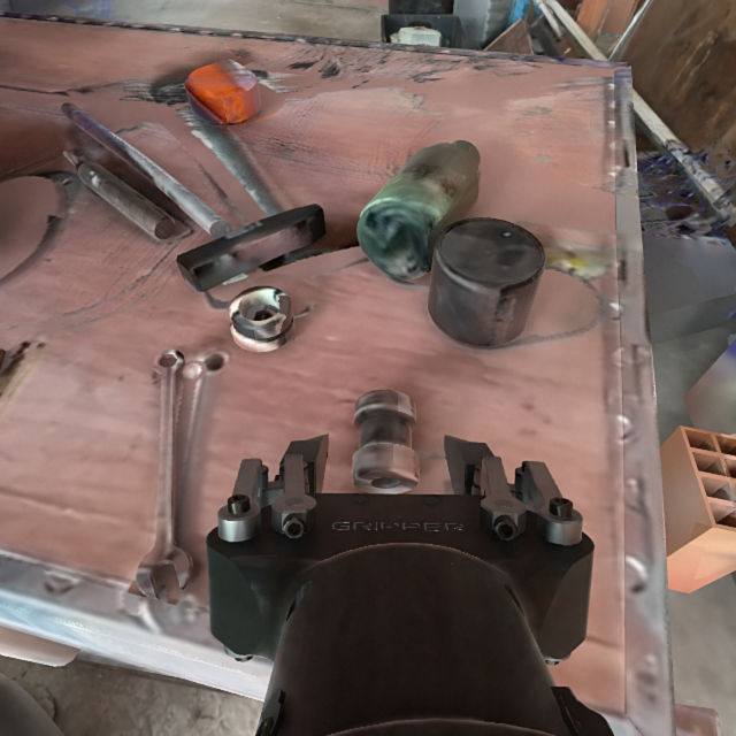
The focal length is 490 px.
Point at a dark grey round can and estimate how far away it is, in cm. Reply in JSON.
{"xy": [449, 309], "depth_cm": 30.0}
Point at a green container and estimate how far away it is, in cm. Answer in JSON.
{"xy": [451, 173], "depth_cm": 34.1}
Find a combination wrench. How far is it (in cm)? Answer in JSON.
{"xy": [166, 500], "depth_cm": 24.4}
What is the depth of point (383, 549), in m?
0.09
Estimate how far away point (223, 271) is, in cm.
33.9
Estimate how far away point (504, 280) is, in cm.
27.5
